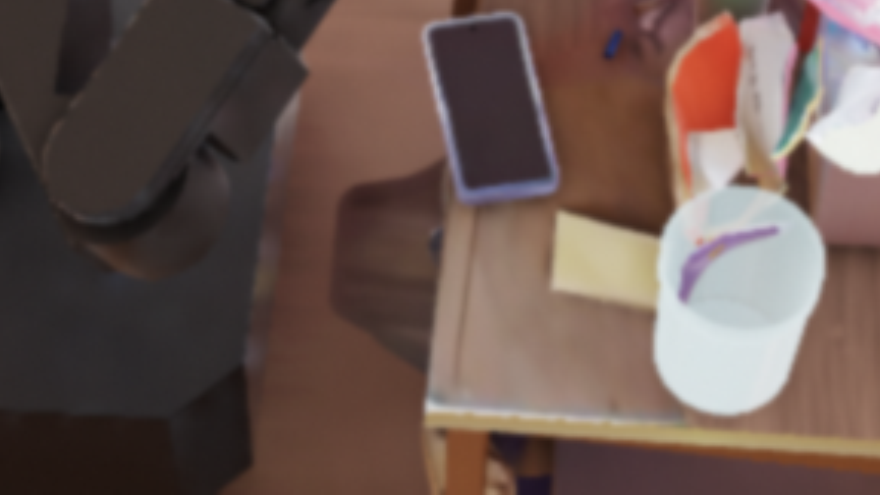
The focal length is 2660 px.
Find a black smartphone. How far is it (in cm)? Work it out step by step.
Position in the image: (484, 151)
Opposite edges: (440, 119), (540, 97)
Apparent span = sqrt((540 - 440)^2 + (119 - 97)^2) = 102 px
Actual span: about 8.0 cm
Distance = focal length * actual span / apparent span = 2660 * 8.0 / 102 = 208.6 cm
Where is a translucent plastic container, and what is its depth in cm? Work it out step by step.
Position in the image: (750, 322)
Opposite edges: (694, 405), (766, 189)
Apparent span = sqrt((766 - 694)^2 + (405 - 189)^2) = 228 px
Actual span: about 16.9 cm
Distance = focal length * actual span / apparent span = 2660 * 16.9 / 228 = 197.2 cm
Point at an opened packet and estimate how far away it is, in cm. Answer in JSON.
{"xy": [713, 90], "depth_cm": 203.5}
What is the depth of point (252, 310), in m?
2.50
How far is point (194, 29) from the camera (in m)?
1.69
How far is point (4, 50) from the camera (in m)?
1.73
